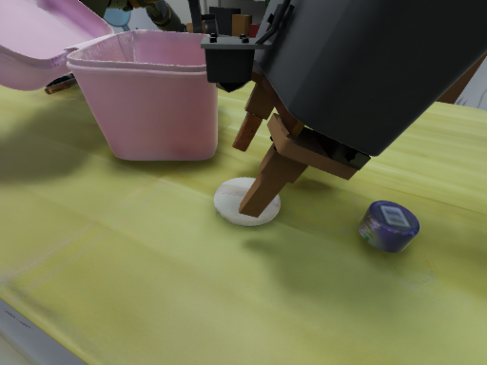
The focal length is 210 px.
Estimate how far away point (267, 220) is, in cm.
16.8
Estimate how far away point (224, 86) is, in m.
0.121
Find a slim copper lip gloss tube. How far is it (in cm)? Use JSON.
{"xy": [56, 88], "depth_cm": 35.8}
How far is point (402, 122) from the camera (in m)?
0.073
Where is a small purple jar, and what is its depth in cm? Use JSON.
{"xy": [393, 232], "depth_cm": 14.6}
